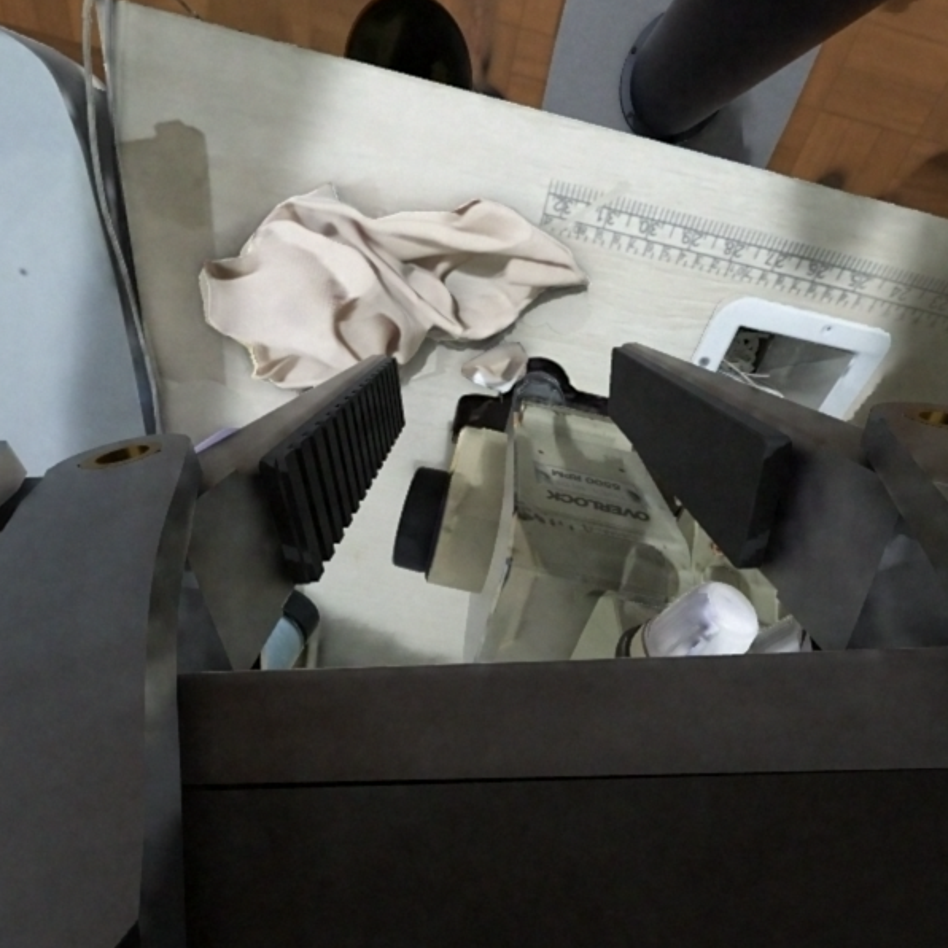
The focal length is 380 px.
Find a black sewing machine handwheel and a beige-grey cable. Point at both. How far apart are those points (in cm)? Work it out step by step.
Black sewing machine handwheel: pixel (427, 500), depth ≈ 20.7 cm
Beige-grey cable: pixel (88, 67), depth ≈ 18.8 cm
Gap in the image plane ≈ 27.4 cm
Depth gap = 20.7 - 18.8 = 1.9 cm
Straight-line distance = √(gap in the image plane² + depth gap²) = √(27.4² + 1.9²) = 27.5 cm
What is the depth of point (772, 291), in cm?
22.5
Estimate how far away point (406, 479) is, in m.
0.298
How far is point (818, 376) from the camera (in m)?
0.258
